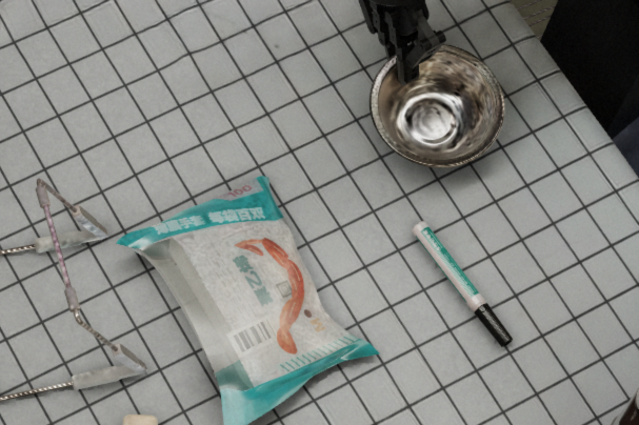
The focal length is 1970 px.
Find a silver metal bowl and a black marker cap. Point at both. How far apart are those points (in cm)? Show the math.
Silver metal bowl: at (453, 132), depth ≈ 198.5 cm
Black marker cap: at (499, 337), depth ≈ 190.0 cm
Difference across the image ≈ 20.5 cm
Depth difference = 198.5 − 190.0 = 8.5 cm
Total distance = √(difference across the image² + depth difference²) = √(20.5² + 8.5²) = 22.2 cm
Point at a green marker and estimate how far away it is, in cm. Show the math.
Location: (455, 276)
Opposite edges: (416, 224), (479, 306)
Apparent size = √((479 − 416)² + (306 − 224)²) = 103 px
Real size ≈ 10.4 cm
Depth = focal length × real size / apparent size = 1970 × 10.4 / 103 = 198.9 cm
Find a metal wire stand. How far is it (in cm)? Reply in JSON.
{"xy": [83, 379], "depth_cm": 185.3}
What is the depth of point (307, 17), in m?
2.047
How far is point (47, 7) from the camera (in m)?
2.028
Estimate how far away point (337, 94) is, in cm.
201.1
